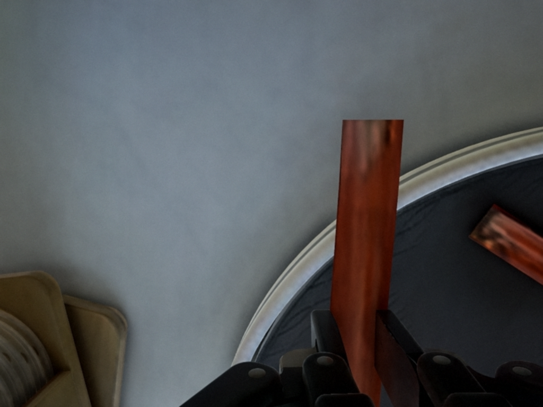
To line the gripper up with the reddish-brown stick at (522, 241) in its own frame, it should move 98 mm to the right and 20 mm up.
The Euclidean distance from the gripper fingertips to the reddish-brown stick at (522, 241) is 118 mm.
